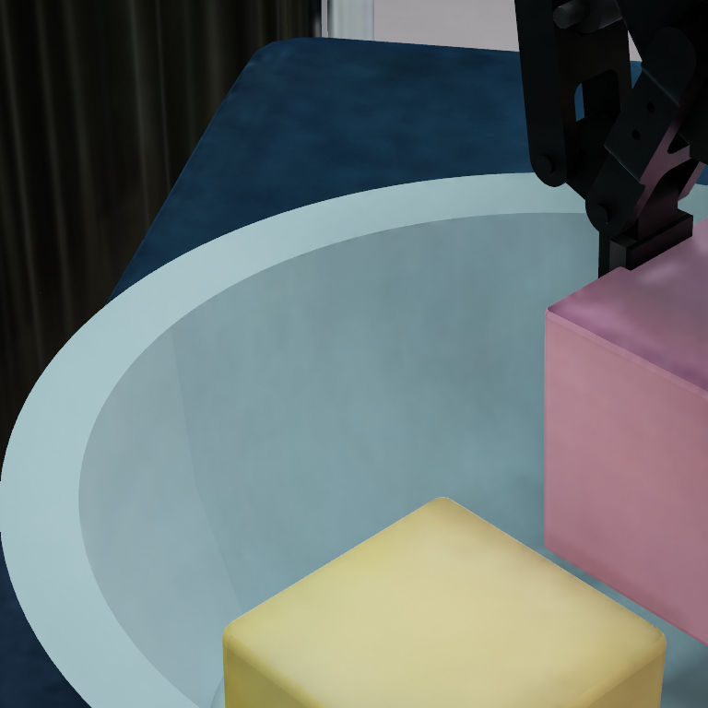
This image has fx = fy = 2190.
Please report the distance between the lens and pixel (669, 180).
roughly 511 mm

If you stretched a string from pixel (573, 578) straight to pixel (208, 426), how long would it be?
roughly 115 mm

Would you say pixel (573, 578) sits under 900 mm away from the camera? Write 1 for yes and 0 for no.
1

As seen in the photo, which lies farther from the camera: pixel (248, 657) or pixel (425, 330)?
pixel (425, 330)

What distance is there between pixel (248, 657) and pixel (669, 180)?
roughly 149 mm

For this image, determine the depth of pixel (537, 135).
roughly 513 mm

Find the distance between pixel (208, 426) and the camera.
roughly 558 mm

